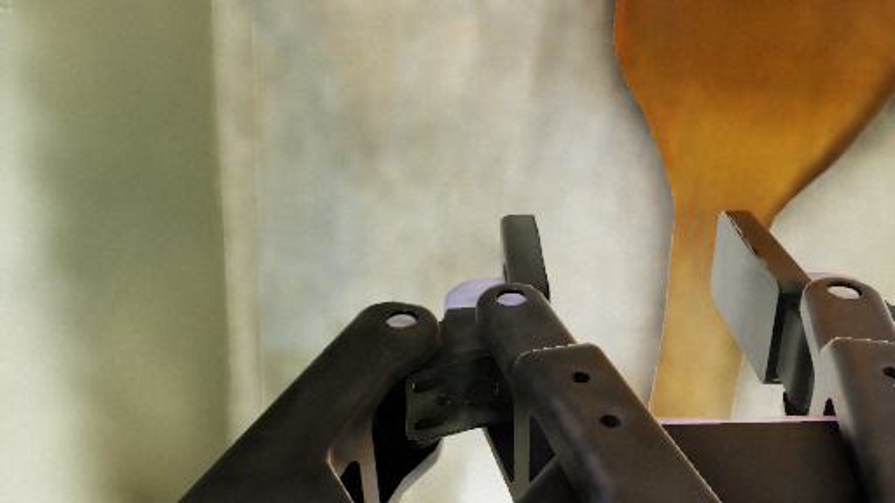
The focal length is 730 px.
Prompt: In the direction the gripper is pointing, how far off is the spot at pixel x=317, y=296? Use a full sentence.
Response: Along the gripper's pointing direction, the spot at pixel x=317, y=296 lies ahead of the fingertips by 2.4 inches.

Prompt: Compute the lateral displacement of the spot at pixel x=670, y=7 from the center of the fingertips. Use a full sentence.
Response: The sideways correction needed to align the end effector with the spot at pixel x=670, y=7 is 0.5 inches right.

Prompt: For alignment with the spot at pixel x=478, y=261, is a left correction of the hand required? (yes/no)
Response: yes

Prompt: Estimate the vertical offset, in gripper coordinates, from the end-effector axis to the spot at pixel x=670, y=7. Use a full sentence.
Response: For the arm to point straight at the spot at pixel x=670, y=7, its up/down shift in the gripper frame is 1.9 inches up.

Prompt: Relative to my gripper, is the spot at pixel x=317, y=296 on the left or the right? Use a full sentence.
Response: Measured against the claw, the spot at pixel x=317, y=296 lies left.

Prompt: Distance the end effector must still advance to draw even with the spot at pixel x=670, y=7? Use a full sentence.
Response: For the fingertips to be even with the spot at pixel x=670, y=7, the arm must advance 1.3 inches.

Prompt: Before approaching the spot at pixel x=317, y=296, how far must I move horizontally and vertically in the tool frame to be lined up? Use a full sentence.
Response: To line the gripper up with the spot at pixel x=317, y=296 in its own frame, it should move 3.4 inches left and 1.9 inches down.

